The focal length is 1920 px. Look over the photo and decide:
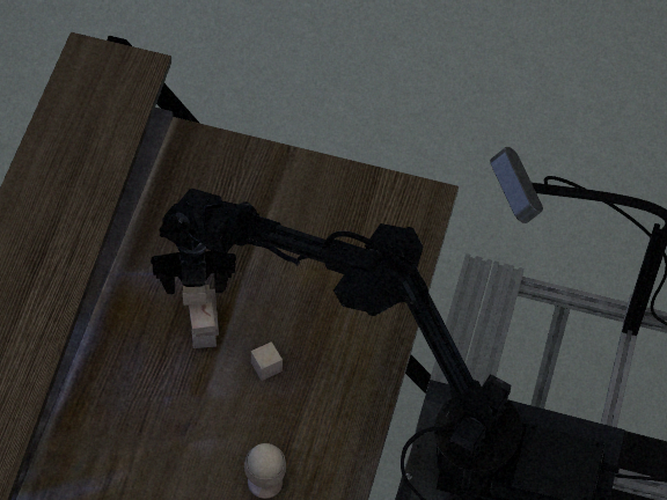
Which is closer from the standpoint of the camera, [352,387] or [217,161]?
[352,387]

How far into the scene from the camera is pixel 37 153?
7.930 feet

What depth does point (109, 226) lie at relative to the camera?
2.37 meters

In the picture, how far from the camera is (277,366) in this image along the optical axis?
2.39m

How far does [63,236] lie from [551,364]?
722 millimetres

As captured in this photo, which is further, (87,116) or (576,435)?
(87,116)

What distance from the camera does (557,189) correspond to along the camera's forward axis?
2.19 m

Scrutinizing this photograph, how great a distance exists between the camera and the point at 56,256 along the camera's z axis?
2.33 metres

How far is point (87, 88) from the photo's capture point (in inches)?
97.44

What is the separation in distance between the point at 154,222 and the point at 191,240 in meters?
0.28

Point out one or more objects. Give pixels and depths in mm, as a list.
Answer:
- flat wooden block [200,320]: 2377 mm
- plain wooden cube [263,366]: 2380 mm
- wooden egg cup [270,485]: 2278 mm

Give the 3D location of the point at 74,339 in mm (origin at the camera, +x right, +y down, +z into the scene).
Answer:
(-327, 113, 2418)

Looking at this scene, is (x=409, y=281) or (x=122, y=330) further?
(x=122, y=330)

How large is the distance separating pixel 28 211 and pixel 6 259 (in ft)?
0.24

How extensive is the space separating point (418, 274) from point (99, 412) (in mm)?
520

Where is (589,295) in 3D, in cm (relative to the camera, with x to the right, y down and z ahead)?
(33.5, 6.0, 251.6)

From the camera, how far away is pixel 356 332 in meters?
2.45

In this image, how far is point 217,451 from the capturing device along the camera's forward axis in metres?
2.35
